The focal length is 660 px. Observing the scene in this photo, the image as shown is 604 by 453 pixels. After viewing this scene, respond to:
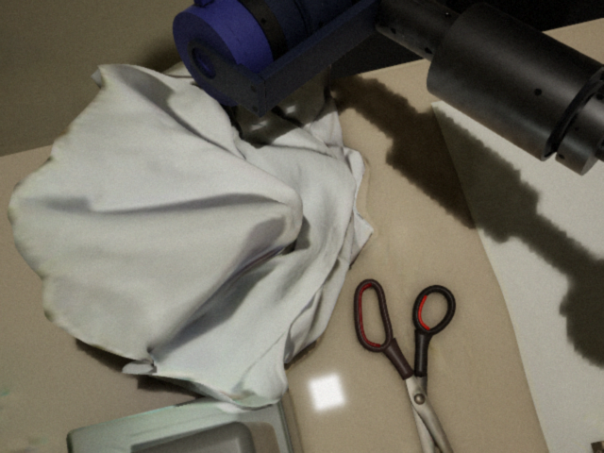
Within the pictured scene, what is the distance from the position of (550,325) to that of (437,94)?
25.4cm

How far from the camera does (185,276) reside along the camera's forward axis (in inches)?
17.15

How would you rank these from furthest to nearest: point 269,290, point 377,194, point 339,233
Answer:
point 377,194, point 339,233, point 269,290

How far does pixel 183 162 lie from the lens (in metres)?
0.450

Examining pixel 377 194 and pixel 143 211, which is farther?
pixel 377 194

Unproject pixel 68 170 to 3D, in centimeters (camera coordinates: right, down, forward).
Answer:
(-15.9, -3.8, 44.9)

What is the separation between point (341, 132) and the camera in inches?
24.46

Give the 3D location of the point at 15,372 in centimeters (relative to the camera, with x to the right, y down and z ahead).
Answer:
(-24.9, 12.7, 57.6)

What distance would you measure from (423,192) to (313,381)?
20.5cm

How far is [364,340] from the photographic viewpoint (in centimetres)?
57.6

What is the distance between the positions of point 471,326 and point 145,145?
32.7 centimetres

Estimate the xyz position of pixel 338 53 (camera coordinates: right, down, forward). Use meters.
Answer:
(0.027, -0.126, 0.483)

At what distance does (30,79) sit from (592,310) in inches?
54.62

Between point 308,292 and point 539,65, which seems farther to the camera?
point 308,292

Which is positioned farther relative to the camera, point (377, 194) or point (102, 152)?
point (377, 194)

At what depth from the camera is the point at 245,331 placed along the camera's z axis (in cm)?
46.6

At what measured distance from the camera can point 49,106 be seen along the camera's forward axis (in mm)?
1543

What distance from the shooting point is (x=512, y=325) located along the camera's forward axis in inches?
23.30

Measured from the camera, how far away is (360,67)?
3.685 feet

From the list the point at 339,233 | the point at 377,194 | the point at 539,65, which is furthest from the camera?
the point at 377,194

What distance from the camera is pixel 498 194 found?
627mm

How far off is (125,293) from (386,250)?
26.0 cm

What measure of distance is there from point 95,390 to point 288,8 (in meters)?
0.356
